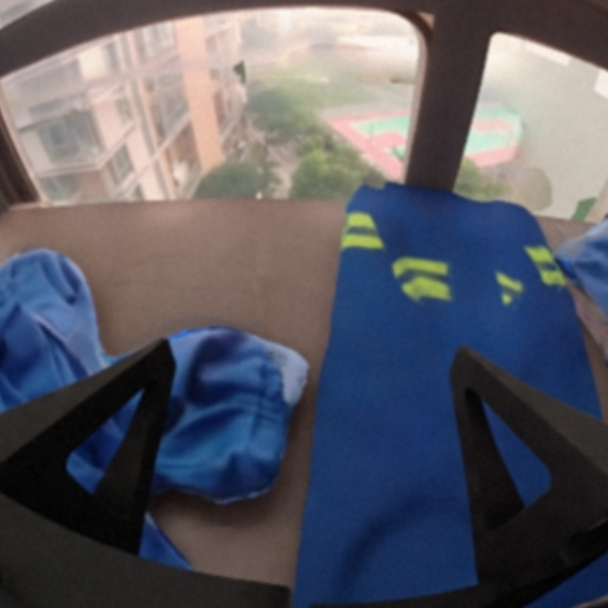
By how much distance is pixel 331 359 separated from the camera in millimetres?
293

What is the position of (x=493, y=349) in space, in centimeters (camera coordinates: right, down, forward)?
(18.1, 4.8, 28.4)

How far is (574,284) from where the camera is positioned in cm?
31.5

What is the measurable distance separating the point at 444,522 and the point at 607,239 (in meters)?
0.42

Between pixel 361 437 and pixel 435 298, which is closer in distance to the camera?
pixel 361 437

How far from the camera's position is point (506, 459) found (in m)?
0.23

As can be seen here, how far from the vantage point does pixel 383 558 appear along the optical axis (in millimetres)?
202

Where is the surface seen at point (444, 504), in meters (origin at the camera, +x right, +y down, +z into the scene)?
(0.109, 0.163, 0.218)

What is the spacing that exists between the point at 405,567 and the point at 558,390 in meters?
0.21

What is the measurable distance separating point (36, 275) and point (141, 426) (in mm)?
330

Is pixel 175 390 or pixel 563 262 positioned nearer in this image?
pixel 175 390

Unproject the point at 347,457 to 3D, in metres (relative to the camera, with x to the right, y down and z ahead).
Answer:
(0.033, 0.122, 0.244)

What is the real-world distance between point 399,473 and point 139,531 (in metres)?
0.20

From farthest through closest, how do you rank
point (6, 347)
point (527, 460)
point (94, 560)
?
point (527, 460) > point (6, 347) > point (94, 560)

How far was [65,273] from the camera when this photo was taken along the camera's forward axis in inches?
12.93

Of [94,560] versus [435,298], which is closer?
[94,560]

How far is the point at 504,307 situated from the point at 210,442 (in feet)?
1.02

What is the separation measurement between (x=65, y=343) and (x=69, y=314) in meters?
0.05

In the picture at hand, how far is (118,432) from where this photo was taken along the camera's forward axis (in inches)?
9.18

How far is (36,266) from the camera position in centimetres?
31.2

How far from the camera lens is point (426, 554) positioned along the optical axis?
0.20 metres

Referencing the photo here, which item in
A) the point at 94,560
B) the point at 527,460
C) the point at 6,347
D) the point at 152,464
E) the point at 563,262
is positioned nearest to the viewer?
the point at 94,560

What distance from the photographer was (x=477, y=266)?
1.165 feet
